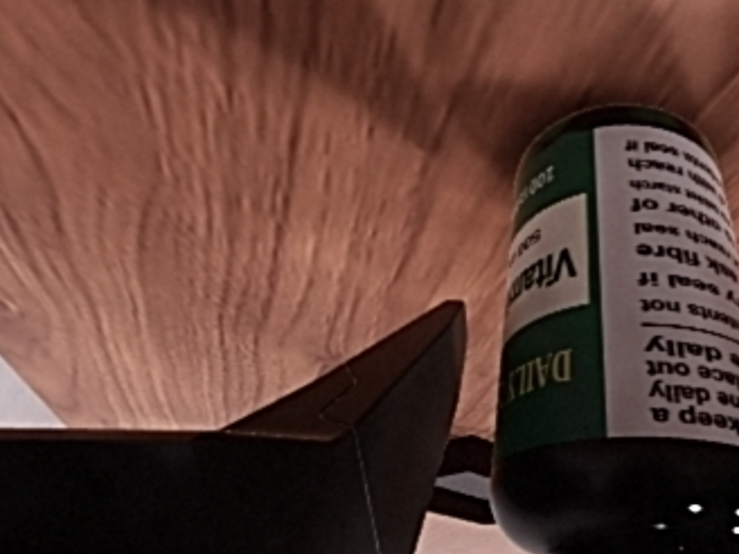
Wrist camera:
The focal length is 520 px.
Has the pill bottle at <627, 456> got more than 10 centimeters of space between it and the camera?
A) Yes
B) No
B) No
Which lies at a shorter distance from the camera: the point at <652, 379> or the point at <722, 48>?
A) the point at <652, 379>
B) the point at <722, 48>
A) the point at <652, 379>
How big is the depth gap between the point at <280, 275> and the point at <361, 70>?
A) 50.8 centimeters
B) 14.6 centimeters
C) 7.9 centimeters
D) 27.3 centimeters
C) 7.9 centimeters
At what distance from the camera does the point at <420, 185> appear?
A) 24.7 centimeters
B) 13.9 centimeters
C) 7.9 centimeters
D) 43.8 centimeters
B) 13.9 centimeters
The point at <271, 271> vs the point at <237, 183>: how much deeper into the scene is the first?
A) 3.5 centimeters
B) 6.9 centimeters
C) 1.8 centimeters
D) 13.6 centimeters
A) 3.5 centimeters
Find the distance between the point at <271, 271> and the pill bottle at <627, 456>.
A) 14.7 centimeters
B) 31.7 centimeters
A) 14.7 centimeters
